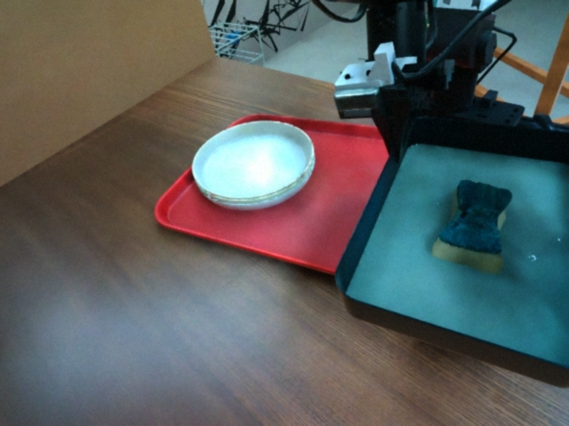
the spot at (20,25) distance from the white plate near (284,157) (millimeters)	505
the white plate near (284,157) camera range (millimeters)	589
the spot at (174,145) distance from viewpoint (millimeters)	703
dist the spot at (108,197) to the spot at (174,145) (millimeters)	157
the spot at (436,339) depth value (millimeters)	276
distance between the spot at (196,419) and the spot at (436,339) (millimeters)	225
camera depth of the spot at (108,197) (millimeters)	615
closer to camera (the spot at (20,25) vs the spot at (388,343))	spot at (388,343)
